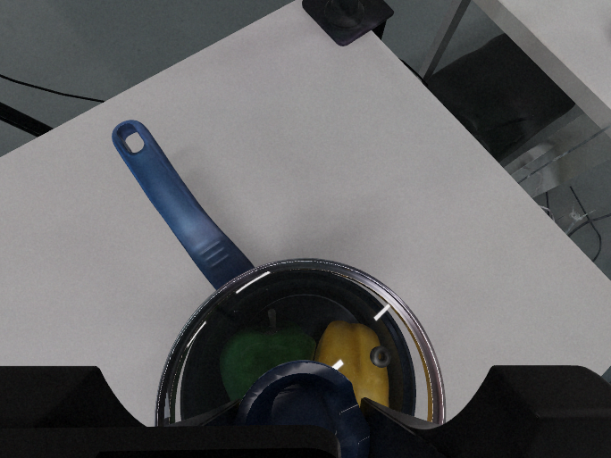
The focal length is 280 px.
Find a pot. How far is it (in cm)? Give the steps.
Location: (163, 188)
Endpoints: (160, 215), (191, 192)
Apparent span = √((191 - 160)² + (215 - 192)²) = 39 px
Physical span ≈ 2.9 cm
Depth = focal length · physical span / apparent span = 280 · 2.9 / 39 = 20.8 cm
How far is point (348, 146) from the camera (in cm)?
35.1
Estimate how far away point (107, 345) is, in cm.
28.4
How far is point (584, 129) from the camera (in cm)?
71.0
